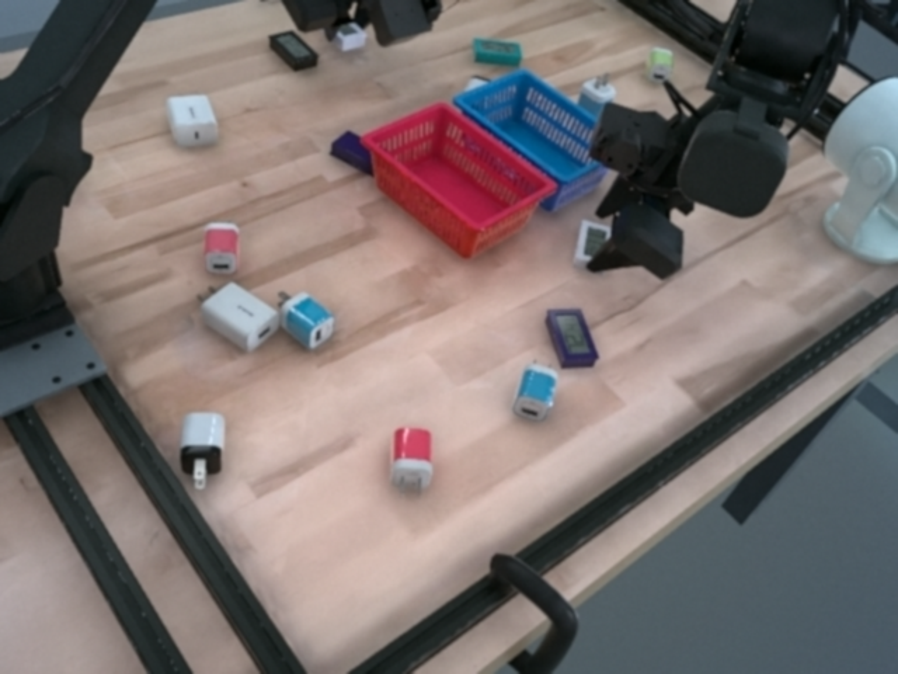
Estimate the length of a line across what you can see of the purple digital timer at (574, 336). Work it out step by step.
True size ≈ 3.4 cm
Edge pixels: (553, 344), (589, 332)
Apparent size = √((589 − 553)² + (344 − 332)²) = 38 px
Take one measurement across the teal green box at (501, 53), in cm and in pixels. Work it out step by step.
True size ≈ 5.9 cm
Edge pixels: (472, 50), (521, 55)
Apparent size = √((521 − 472)² + (55 − 50)²) = 49 px
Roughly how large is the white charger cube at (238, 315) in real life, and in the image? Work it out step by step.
True size ≈ 5.6 cm
Edge pixels: (210, 297), (269, 336)
Apparent size = √((269 − 210)² + (336 − 297)²) = 71 px
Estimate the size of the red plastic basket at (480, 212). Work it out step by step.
True size ≈ 16.1 cm
Edge pixels: (390, 123), (520, 230)
Apparent size = √((520 − 390)² + (230 − 123)²) = 168 px
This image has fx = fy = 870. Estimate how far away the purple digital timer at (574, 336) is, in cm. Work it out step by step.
Depth = focal length × true size ÷ apparent size = 870 × 3.4 ÷ 38 = 77.8 cm
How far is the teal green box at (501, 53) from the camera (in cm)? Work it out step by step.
Depth = focal length × true size ÷ apparent size = 870 × 5.9 ÷ 49 = 104.8 cm
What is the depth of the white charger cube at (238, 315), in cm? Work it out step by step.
Depth = focal length × true size ÷ apparent size = 870 × 5.6 ÷ 71 = 68.6 cm
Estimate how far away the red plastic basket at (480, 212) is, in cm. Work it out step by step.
Depth = focal length × true size ÷ apparent size = 870 × 16.1 ÷ 168 = 83.4 cm
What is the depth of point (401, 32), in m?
0.90
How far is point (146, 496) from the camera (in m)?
0.60
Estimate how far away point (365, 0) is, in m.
0.89
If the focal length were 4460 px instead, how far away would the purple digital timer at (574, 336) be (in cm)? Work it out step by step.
Depth = focal length × true size ÷ apparent size = 4460 × 3.4 ÷ 38 = 399.1 cm
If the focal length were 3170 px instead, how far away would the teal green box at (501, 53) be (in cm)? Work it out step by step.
Depth = focal length × true size ÷ apparent size = 3170 × 5.9 ÷ 49 = 381.7 cm
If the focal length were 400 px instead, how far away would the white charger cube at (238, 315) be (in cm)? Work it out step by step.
Depth = focal length × true size ÷ apparent size = 400 × 5.6 ÷ 71 = 31.5 cm
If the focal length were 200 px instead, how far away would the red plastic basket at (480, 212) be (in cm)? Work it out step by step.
Depth = focal length × true size ÷ apparent size = 200 × 16.1 ÷ 168 = 19.2 cm
